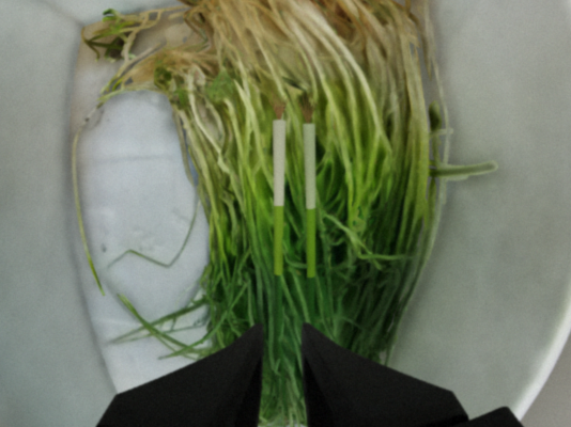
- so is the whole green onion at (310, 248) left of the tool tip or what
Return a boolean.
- false
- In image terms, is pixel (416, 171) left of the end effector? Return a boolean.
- false
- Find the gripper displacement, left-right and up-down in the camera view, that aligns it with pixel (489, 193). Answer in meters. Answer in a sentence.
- To aim the arm at pixel (489, 193), jog it 0.129 m right and 0.057 m up.
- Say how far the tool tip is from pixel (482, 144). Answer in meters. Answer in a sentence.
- The gap from the gripper tips to pixel (482, 144) is around 0.165 m.
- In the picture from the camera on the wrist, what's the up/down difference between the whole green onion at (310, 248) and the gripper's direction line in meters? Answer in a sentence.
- The TCP, moving up or down in the tool frame to center on the whole green onion at (310, 248), needs to go 0.009 m up.
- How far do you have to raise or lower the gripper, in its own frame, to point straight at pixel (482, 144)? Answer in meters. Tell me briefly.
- Move 0.088 m up.
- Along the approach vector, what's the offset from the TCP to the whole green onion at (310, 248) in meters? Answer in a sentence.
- Only counting the approach direction, the whole green onion at (310, 248) is forward of the fingertip plane by 0.090 m.
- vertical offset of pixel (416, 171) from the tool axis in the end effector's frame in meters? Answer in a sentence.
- From the hand camera's perspective, pixel (416, 171) is offset from the gripper centerline by 0.066 m up.
